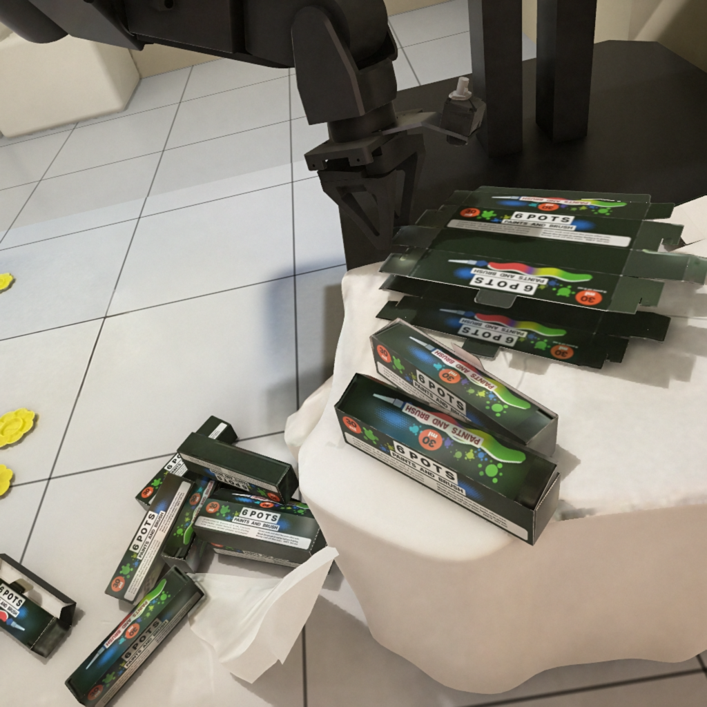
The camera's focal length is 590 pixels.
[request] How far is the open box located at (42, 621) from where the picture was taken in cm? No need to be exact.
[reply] 71 centimetres.
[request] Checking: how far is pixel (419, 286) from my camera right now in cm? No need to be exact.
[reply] 58 centimetres.
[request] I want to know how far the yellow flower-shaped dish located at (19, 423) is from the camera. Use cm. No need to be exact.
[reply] 102 centimetres.
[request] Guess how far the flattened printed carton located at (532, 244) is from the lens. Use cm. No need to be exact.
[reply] 49 centimetres.
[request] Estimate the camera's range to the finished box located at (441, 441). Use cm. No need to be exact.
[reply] 39 centimetres.
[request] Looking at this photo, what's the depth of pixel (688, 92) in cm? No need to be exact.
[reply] 89 centimetres.
